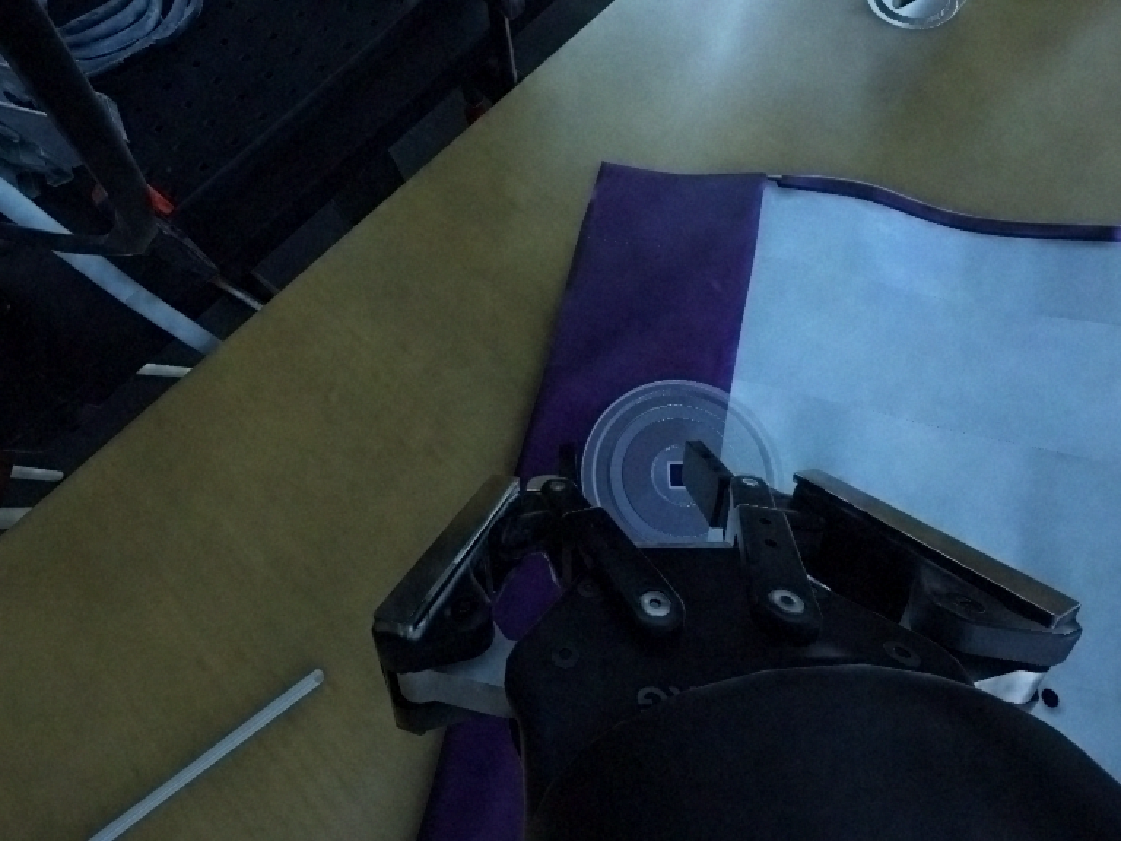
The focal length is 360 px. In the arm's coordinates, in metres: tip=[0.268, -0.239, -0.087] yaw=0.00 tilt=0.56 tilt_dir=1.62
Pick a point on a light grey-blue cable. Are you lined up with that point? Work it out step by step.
Light grey-blue cable: pixel (107, 275)
Going straight down, the gripper lands at: (625, 460)
Error right in the picture ≈ -0.287 m
Error up in the picture ≈ 0.106 m
Picture right, in the arm's axes = (cos(yaw), sin(yaw)) = (cos(0.00), sin(0.00)) = (1.000, 0.000)
Picture up, in the arm's axes = (-sin(yaw), cos(yaw)) = (0.000, 1.000)
Move = error right × picture right + error up × picture up = -0.287 × (1.000, 0.000) + 0.106 × (0.000, 1.000) = (-0.287, 0.106) m
Goal = tip + move = (0.268, -0.239) + (-0.287, 0.106) = (-0.019, -0.133) m
Length of the move = √((-0.287)² + 0.106²) = 0.306 m
Lined up (within 0.02 m)? 0.306 ≥ 0.02, so no
